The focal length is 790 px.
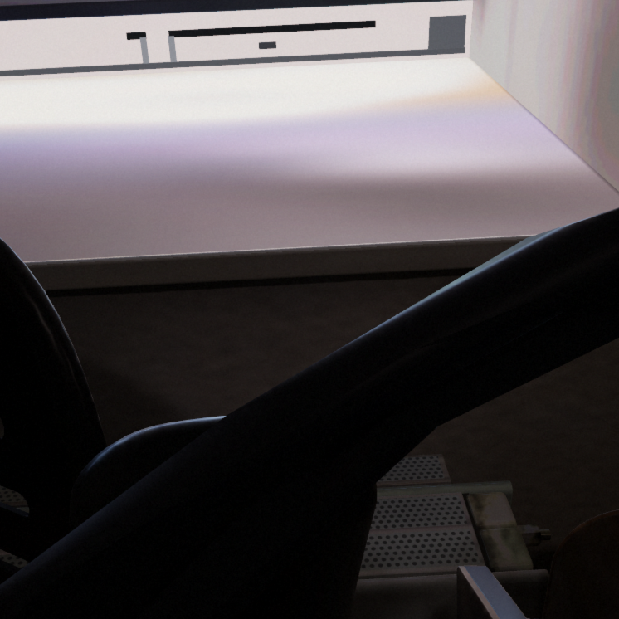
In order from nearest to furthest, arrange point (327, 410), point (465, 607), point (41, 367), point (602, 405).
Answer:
point (327, 410)
point (465, 607)
point (41, 367)
point (602, 405)

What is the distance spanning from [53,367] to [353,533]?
0.466ft

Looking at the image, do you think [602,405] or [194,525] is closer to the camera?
[194,525]

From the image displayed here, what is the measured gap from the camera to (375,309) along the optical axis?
20.62 inches

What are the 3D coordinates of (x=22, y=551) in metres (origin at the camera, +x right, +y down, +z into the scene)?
(-0.099, 0.084, 0.270)

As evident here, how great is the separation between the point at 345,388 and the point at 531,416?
0.546 m

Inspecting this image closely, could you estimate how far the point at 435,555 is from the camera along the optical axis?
48.3cm

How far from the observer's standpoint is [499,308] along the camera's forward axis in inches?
2.21

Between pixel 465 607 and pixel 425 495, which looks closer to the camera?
pixel 465 607

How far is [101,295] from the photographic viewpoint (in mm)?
507

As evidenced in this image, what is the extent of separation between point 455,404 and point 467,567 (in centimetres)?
13.1

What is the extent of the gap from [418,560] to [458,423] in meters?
0.125

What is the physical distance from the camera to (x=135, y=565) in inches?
2.38

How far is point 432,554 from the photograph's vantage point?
0.484 m

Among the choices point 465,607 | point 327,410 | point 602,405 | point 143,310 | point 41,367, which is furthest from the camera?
point 602,405

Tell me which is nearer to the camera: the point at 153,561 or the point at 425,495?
the point at 153,561

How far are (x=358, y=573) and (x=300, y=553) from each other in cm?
3.4

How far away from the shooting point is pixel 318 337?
532mm

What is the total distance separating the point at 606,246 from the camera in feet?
0.179

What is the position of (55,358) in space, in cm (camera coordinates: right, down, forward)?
(-8.0, 1.5, 24.6)

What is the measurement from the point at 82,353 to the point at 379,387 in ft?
1.625

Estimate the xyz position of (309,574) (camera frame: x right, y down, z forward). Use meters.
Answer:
(0.000, 0.051, 0.152)

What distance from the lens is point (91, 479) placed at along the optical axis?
0.404 feet
